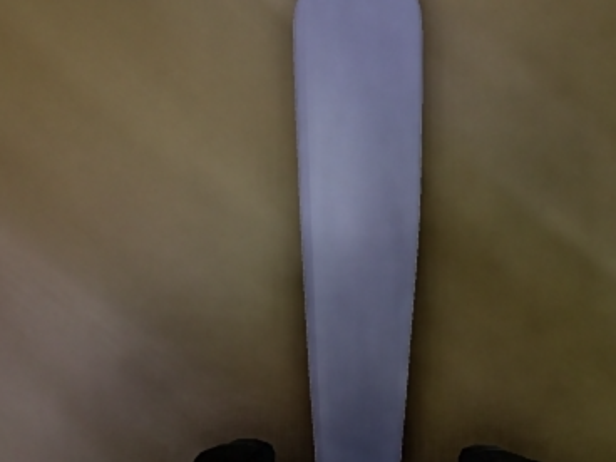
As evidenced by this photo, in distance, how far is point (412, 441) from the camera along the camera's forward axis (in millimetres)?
125

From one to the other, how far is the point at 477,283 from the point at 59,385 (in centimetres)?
6.5

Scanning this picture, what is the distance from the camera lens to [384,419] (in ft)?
0.401

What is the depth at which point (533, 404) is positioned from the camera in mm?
124

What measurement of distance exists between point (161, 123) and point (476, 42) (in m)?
0.050

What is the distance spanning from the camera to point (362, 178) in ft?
0.399

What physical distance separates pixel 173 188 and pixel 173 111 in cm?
1.2

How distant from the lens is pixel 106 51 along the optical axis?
0.128 metres

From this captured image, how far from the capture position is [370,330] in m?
0.122

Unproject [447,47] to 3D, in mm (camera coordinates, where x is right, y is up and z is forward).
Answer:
(22, 29, 125)

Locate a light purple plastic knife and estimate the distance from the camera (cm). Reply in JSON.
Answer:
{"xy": [362, 256], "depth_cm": 12.2}

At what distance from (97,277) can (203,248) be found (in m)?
0.016

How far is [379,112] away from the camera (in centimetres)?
12.2

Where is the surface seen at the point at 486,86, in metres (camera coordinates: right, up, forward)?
(0.028, 0.023, 0.124)

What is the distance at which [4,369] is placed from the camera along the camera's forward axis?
0.129 metres
